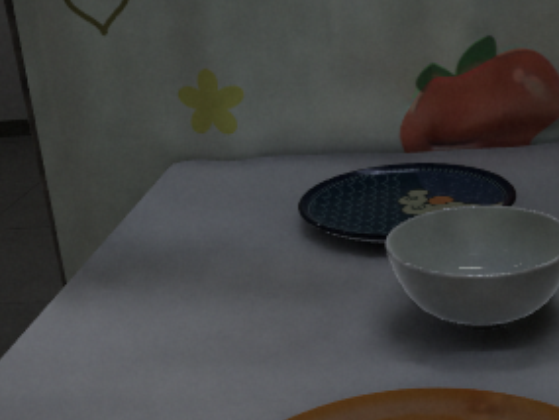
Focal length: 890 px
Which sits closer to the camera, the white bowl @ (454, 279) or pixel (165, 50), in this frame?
the white bowl @ (454, 279)

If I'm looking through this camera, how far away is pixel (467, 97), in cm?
85.6 cm

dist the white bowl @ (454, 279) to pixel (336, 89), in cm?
42.7 cm

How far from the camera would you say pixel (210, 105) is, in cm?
89.4 cm

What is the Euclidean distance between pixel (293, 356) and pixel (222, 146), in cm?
42.4 cm

